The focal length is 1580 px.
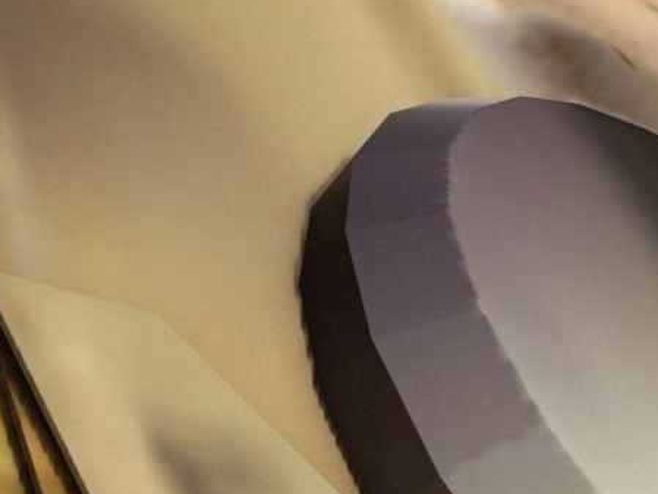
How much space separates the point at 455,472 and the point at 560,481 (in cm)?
1.0

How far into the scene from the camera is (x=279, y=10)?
24.9 cm

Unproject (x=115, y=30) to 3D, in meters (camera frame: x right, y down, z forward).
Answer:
(-0.029, -0.029, 0.211)

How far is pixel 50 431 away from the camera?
146 mm

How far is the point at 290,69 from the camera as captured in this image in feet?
0.78

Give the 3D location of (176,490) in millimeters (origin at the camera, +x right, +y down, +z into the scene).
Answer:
(-14, 23, 146)

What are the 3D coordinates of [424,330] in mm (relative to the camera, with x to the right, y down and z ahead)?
(10, 9, 172)

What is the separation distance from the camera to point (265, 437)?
0.523ft

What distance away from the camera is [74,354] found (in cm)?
15.0

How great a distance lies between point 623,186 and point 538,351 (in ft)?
0.20

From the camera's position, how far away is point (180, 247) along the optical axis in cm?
18.2

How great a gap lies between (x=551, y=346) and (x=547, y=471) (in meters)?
0.02

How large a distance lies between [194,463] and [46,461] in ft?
0.05

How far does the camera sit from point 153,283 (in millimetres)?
174

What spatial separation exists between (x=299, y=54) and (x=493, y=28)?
0.246 feet

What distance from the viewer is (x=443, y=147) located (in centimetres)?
20.0

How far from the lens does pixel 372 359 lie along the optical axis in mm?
172
